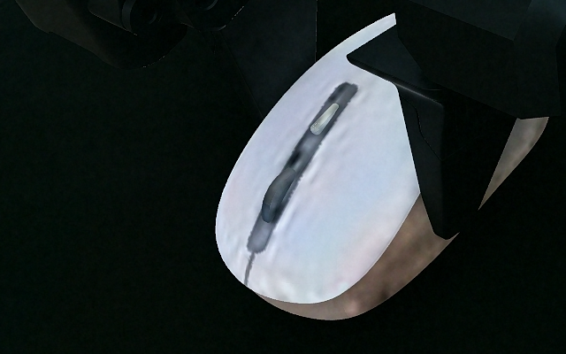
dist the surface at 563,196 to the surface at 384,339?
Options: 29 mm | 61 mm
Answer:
61 mm
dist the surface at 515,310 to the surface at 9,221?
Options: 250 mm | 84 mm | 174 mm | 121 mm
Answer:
174 mm
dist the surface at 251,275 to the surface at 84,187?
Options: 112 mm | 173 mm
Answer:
112 mm
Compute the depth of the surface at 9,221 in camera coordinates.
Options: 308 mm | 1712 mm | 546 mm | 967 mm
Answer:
546 mm
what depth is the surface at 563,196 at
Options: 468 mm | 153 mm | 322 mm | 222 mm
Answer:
468 mm
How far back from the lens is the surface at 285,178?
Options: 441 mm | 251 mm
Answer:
441 mm
